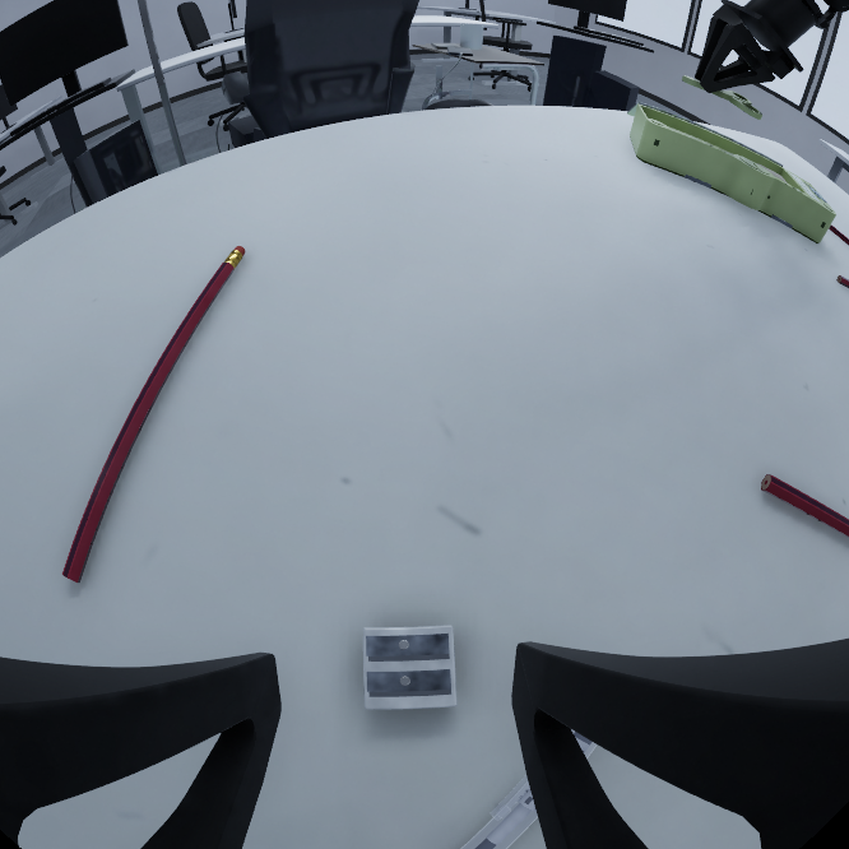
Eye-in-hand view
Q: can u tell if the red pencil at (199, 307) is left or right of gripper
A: For the red pencil at (199, 307), it's left.
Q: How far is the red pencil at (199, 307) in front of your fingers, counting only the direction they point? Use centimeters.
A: The red pencil at (199, 307): 11.2 centimeters.
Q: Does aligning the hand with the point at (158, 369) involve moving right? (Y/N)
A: N.
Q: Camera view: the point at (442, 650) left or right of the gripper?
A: Right for the point at (442, 650).
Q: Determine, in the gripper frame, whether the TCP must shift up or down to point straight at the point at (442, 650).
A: In the gripper's frame, pointing straight at the point at (442, 650) requires the gripper to move down.
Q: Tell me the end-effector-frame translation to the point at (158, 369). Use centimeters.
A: The gripper should go 11.1 centimeters left, 7.5 centimeters up and 9.2 centimeters forward.
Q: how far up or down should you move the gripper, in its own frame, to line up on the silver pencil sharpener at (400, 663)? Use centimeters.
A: It's 1.7 centimeters down in the gripper's frame.
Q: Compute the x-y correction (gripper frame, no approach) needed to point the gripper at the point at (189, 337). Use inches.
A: Shift 4.1 inches left and 3.7 inches up.
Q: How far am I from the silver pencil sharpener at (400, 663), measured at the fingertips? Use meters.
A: It's 0.040 meters.
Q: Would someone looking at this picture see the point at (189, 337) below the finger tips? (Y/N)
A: N.
